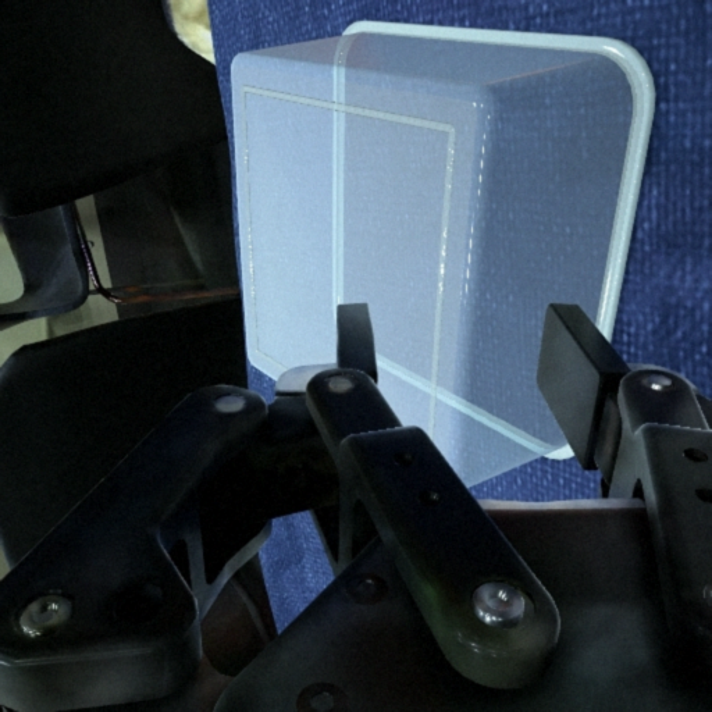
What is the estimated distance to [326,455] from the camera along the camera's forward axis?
12.5 cm

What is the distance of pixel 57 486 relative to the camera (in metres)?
0.849

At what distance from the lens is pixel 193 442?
0.109 m

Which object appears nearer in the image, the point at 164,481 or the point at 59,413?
the point at 164,481

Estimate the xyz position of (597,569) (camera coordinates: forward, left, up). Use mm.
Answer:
(90, -30, -26)

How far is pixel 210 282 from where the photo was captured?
2.013 meters

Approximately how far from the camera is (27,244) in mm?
1657

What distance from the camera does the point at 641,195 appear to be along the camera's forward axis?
0.205 meters

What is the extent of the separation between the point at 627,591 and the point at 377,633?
0.100 ft

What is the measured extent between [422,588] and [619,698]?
0.022m

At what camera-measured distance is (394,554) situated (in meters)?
0.088

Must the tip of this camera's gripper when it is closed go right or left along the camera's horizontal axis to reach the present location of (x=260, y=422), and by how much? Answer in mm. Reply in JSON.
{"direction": "left", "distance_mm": 39}

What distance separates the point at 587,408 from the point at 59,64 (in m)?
0.581

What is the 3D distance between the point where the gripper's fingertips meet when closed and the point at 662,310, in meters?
0.074

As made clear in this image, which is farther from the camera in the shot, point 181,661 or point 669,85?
point 669,85

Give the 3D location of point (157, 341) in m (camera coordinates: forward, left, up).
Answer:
(0.806, 0.217, 0.016)

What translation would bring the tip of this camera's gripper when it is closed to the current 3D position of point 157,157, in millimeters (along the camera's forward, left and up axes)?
(491, 202, 175)

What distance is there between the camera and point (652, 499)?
0.313 feet

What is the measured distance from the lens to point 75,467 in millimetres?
849

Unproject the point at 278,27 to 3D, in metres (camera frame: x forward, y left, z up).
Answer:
(0.307, 0.032, 0.137)

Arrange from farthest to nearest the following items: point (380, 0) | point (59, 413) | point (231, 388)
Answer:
point (59, 413) → point (380, 0) → point (231, 388)

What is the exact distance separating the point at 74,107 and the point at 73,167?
48 millimetres

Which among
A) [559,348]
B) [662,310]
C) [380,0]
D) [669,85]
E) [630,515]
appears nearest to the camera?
[630,515]

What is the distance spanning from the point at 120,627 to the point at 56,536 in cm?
1.8

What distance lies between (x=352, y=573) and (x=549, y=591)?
0.077 ft

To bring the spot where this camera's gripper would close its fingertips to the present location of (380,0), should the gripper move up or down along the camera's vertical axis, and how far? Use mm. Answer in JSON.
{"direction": "up", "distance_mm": 122}

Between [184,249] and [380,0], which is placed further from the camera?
[184,249]
